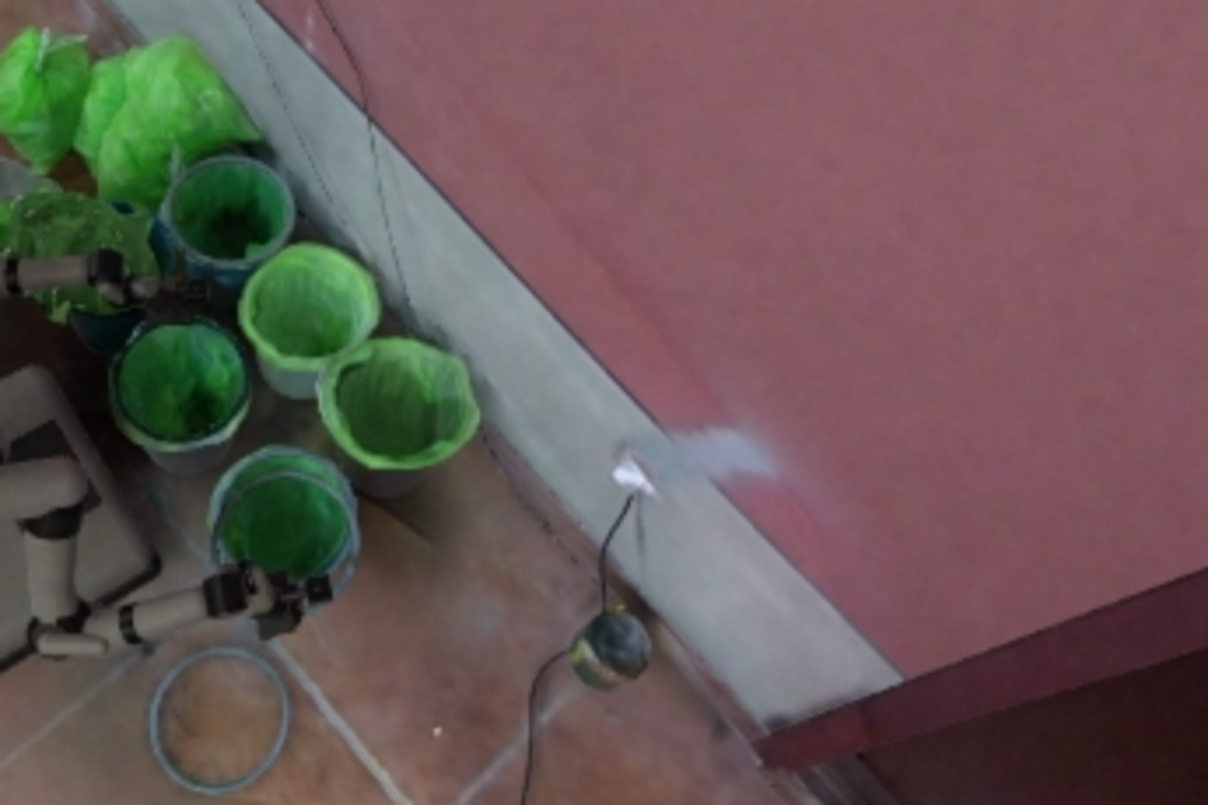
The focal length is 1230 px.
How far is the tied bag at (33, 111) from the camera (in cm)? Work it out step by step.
Actual span ~ 30.5 cm
Edge pixels: (26, 160), (46, 28)
Span in pixels = sqrt((46 - 26)**2 + (160 - 28)**2) = 134 px
Depth = focal length * actual span / span in pixels = 1230 * 30.5 / 134 = 280.0 cm
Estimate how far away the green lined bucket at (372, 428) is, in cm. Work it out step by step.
Actual span ~ 28.3 cm
Edge pixels: (332, 435), (468, 387)
Span in pixels = sqrt((468 - 332)**2 + (435 - 387)**2) = 144 px
Depth = focal length * actual span / span in pixels = 1230 * 28.3 / 144 = 241.7 cm
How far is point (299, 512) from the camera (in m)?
2.490
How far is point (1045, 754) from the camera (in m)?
2.530
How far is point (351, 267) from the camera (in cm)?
252.7
